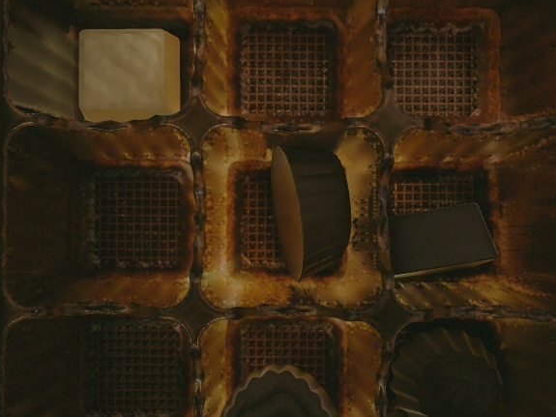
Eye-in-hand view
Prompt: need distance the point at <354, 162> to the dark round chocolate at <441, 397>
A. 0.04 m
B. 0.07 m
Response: B.

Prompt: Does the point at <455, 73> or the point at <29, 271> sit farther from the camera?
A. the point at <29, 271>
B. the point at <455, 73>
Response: B.

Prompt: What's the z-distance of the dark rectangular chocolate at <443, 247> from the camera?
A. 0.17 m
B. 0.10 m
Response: A.

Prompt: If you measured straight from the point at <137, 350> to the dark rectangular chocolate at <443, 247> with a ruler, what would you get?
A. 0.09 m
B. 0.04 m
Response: A.

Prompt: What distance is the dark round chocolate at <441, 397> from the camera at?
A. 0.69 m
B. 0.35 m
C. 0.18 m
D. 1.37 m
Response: C.

